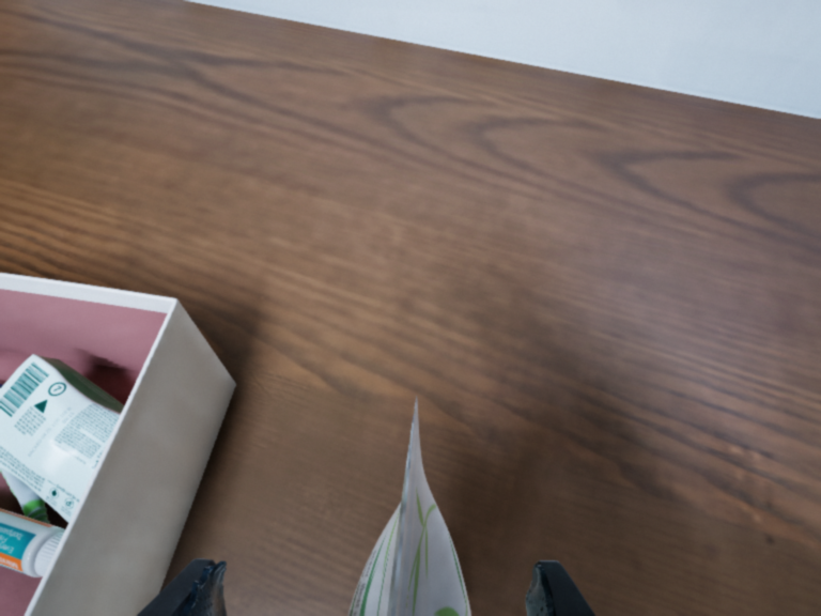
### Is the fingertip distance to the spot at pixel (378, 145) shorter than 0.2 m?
No

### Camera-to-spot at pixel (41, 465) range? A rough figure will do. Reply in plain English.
Measured from the camera, the spot at pixel (41, 465) is 0.25 m away.

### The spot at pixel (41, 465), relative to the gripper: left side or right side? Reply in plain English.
To line up with the spot at pixel (41, 465), the gripper must shift left.

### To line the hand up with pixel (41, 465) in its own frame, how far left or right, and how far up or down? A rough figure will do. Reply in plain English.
The alignment correction needed for pixel (41, 465) in gripper coordinates is 0.17 m left and 0.09 m down.

